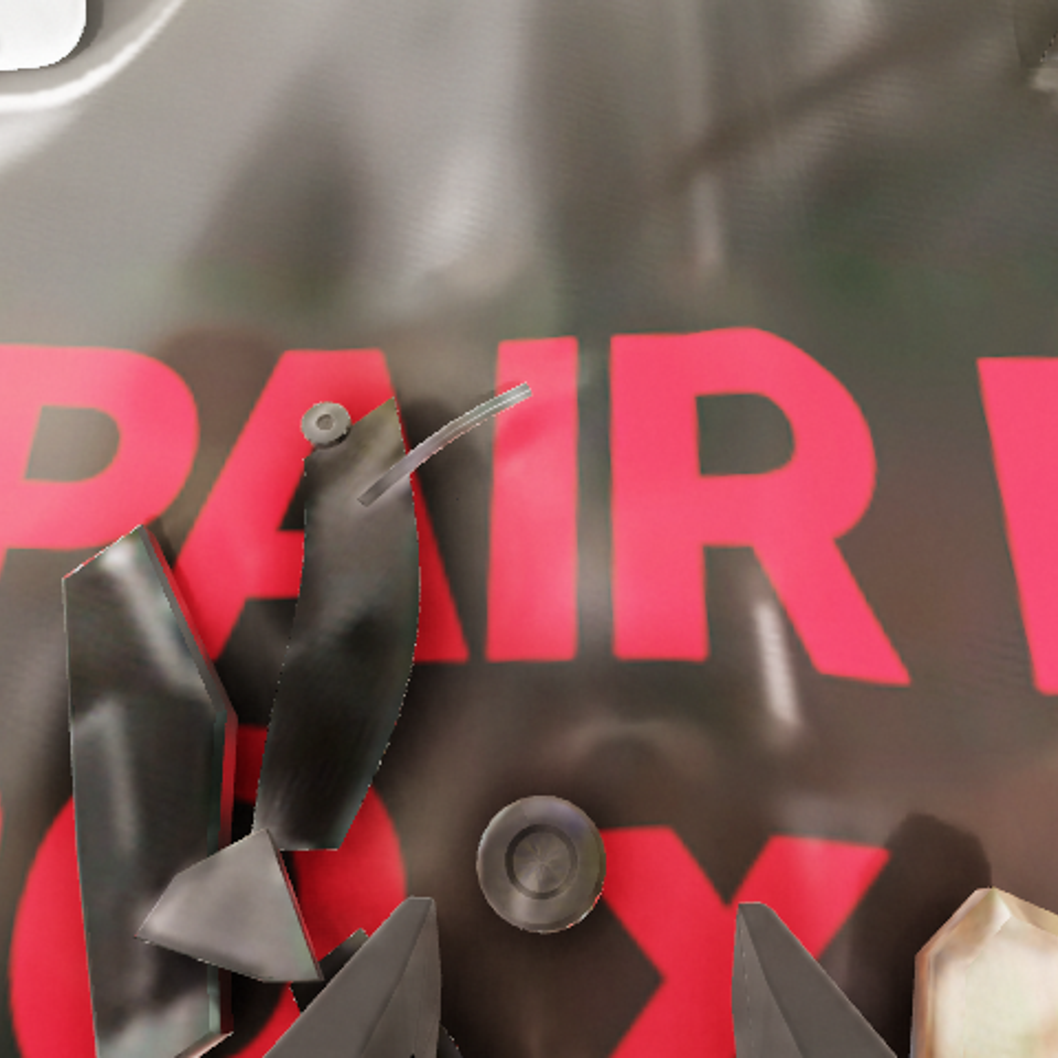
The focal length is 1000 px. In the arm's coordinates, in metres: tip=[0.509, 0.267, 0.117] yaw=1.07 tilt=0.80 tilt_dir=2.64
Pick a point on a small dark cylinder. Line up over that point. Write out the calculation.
Small dark cylinder: at (563, 878)
Going straight down, the gripper lands at: (585, 947)
Offset right in the picture ≈ -0.002 m
Offset up in the picture ≈ 0.008 m
Picture right, in the arm's axes = (cos(yaw), sin(yaw)) = (cos(1.07), sin(1.07)) = (0.480, 0.877)
Picture up, in the arm's axes = (-sin(yaw), cos(yaw)) = (-0.877, 0.480)
Move = offset right * picture right + offset up * picture up = -0.002 * (0.480, 0.877) + 0.008 * (-0.877, 0.480) = (-0.008, 0.002) m
Target = tip + move = (0.509, 0.267) + (-0.008, 0.002) = (0.501, 0.269) m
Distance to move = sqrt((-0.008)^2 + 0.002^2) = 0.008 m
Lined up already (within 0.02 m)? 0.008 < 0.02, so yes
